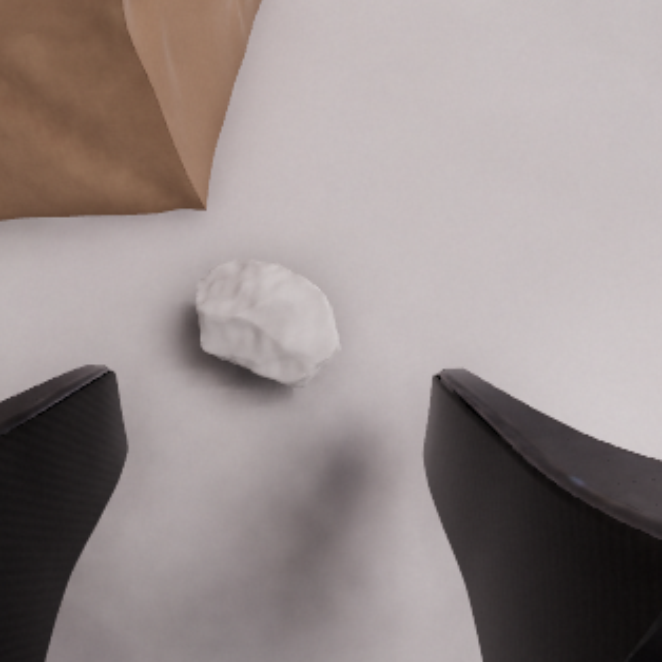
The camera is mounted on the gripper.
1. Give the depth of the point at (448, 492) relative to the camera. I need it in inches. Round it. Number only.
3
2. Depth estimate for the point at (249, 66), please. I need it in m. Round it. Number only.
0.16
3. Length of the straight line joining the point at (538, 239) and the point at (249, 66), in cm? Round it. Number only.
12
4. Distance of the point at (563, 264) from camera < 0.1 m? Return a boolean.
False
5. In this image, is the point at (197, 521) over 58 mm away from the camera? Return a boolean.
True
